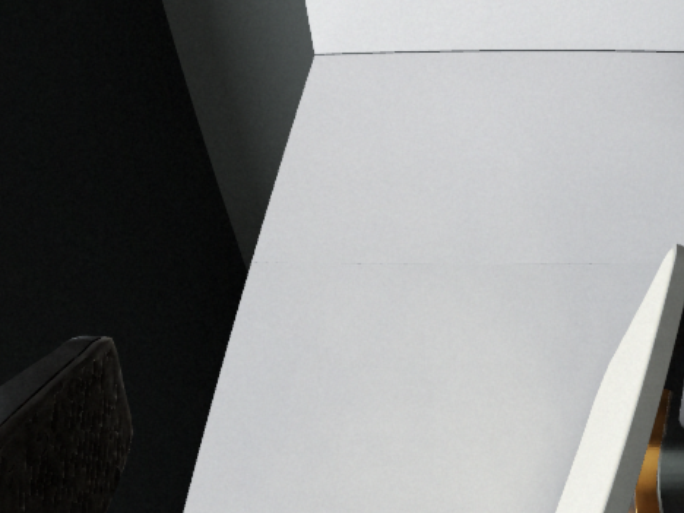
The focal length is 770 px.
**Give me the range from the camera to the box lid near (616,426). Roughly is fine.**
51 cm

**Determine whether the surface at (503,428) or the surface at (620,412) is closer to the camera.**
the surface at (620,412)

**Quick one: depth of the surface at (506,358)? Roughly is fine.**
83 cm

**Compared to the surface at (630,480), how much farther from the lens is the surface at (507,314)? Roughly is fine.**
44 cm

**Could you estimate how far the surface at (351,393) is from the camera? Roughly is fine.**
83 cm

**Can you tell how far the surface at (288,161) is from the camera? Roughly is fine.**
112 cm

